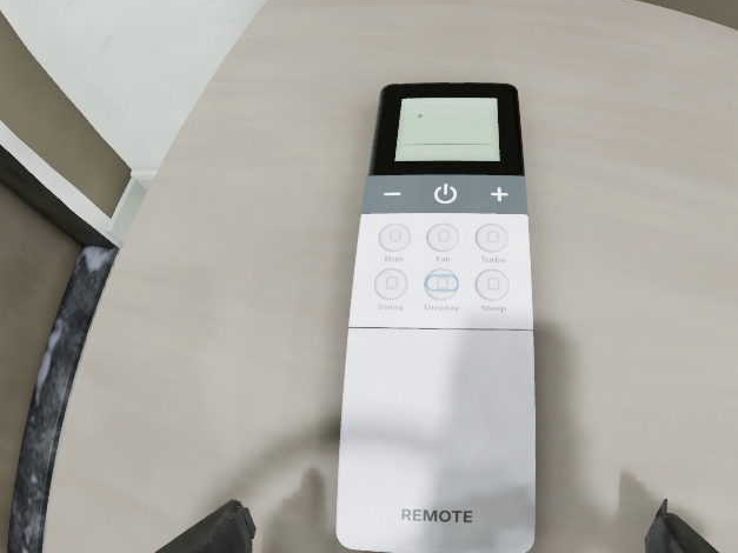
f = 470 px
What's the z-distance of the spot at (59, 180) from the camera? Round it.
0.51 m
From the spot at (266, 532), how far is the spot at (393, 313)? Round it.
0.08 m
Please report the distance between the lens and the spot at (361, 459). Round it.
0.12 m
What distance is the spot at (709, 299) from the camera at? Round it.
0.14 m
